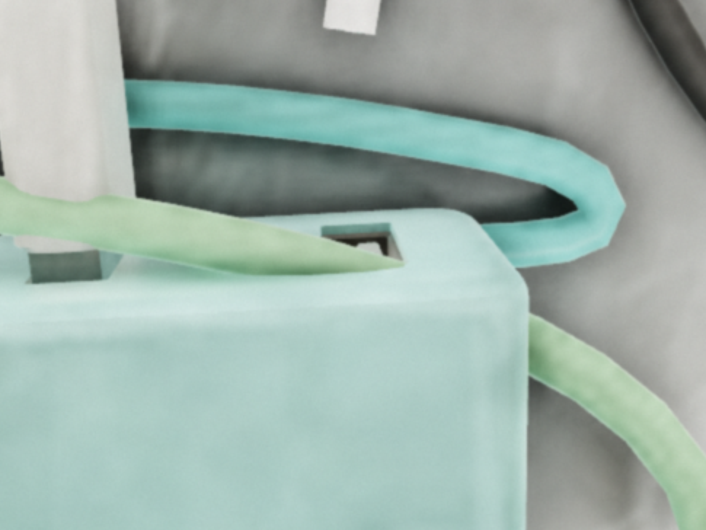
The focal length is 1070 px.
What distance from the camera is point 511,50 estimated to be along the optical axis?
87mm

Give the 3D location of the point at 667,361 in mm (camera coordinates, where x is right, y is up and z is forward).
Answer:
(28, -9, 94)

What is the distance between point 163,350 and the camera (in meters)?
0.064

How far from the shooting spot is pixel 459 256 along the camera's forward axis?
0.071 m

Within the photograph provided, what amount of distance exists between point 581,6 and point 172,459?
48 millimetres

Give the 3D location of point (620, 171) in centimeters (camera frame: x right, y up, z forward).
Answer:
(2.2, 0.8, 9.0)

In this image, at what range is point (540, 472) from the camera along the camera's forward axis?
96mm

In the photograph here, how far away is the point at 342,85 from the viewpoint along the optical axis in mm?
87

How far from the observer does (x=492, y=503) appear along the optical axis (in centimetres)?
6.8

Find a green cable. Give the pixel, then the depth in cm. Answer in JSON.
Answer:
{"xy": [117, 213], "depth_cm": 6.7}

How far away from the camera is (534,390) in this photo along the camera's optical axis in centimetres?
9.4

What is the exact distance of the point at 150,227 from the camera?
0.221 ft

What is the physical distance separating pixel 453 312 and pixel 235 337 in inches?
0.52

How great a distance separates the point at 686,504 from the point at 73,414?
1.60 inches

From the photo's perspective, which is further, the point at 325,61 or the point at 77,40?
the point at 325,61
